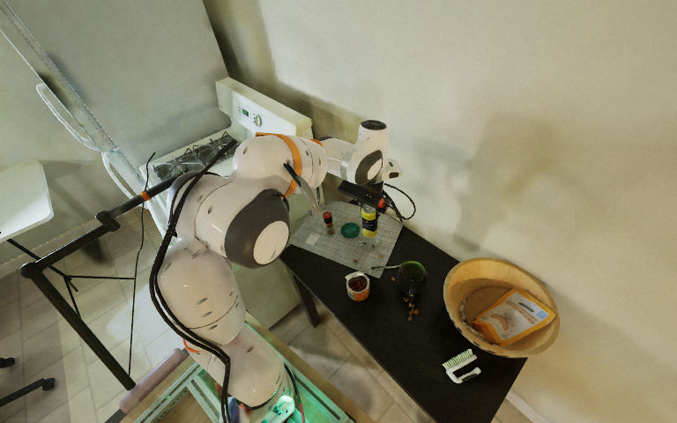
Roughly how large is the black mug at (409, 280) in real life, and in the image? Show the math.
Physical size ≈ 11.8 cm
Edges: (401, 289), (423, 265)
Size in pixels = √((423 - 401)² + (289 - 265)²) = 33 px
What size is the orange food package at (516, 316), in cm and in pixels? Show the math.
Physical size ≈ 19.6 cm
Edges: (488, 339), (537, 300)
Size in pixels = √((537 - 488)² + (339 - 300)²) = 63 px
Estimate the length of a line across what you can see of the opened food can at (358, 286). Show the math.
Physical size ≈ 10.1 cm
Edges: (356, 272), (360, 300)
Size in pixels = √((360 - 356)² + (300 - 272)²) = 28 px
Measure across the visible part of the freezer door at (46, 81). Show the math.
Physical size ≈ 11.6 cm
Edges: (37, 89), (59, 72)
Size in pixels = √((59 - 37)² + (89 - 72)²) = 28 px
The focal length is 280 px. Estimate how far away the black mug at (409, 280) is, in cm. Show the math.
Depth = focal length × physical size / size in pixels = 280 × 11.8 / 33 = 100.1 cm
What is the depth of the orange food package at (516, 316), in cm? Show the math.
Depth = focal length × physical size / size in pixels = 280 × 19.6 / 63 = 87.1 cm
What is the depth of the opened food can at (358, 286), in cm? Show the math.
Depth = focal length × physical size / size in pixels = 280 × 10.1 / 28 = 101.0 cm
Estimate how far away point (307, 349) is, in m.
1.64
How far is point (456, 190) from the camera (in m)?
0.94
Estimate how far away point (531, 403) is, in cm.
126.4
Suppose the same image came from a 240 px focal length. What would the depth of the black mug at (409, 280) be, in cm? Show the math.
Depth = focal length × physical size / size in pixels = 240 × 11.8 / 33 = 85.8 cm
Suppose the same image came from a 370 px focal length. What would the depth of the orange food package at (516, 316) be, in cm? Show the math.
Depth = focal length × physical size / size in pixels = 370 × 19.6 / 63 = 115.1 cm
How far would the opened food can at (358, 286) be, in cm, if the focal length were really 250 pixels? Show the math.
Depth = focal length × physical size / size in pixels = 250 × 10.1 / 28 = 90.2 cm
